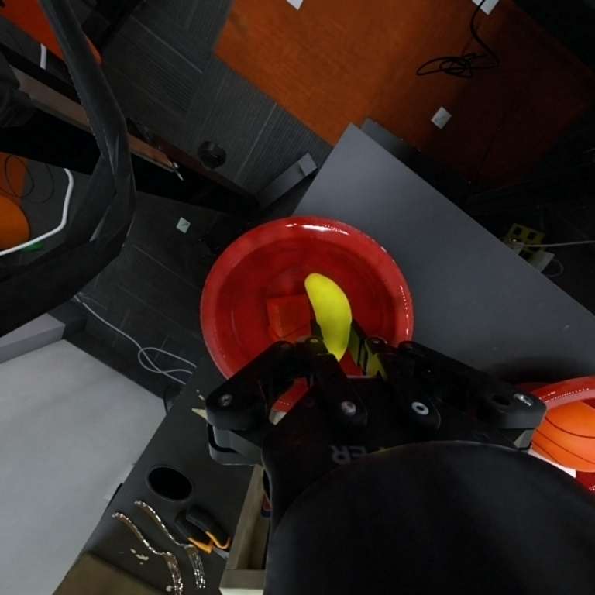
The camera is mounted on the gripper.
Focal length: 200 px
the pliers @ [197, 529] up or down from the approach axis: down
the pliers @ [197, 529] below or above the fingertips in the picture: below
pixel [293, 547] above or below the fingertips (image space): below
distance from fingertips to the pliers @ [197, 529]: 44.2 cm
